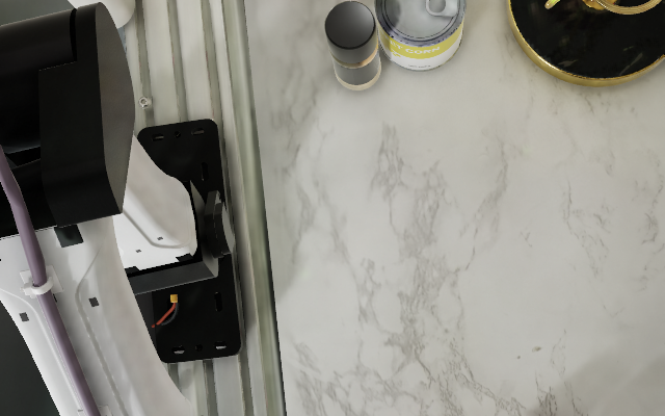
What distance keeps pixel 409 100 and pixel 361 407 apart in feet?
0.86

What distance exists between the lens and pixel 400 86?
910 millimetres

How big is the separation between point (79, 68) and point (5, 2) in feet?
1.69

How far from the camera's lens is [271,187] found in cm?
90.4

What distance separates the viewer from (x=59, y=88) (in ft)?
1.57

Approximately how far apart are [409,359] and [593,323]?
6.03 inches

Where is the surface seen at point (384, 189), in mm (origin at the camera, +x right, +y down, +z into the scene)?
(45, -15, 896)

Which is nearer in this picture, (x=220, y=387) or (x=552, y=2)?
(x=552, y=2)

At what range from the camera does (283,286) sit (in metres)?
0.89

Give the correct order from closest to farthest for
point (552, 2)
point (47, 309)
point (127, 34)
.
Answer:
point (47, 309) < point (552, 2) < point (127, 34)

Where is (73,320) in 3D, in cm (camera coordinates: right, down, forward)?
(-12.2, 5.3, 49.6)

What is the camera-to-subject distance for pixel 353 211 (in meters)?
0.90

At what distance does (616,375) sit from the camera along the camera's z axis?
0.85 meters

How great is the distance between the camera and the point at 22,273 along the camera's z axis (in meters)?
0.48

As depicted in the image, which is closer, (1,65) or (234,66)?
(1,65)

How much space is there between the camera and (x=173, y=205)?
70.0 centimetres

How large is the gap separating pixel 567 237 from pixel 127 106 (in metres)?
0.47
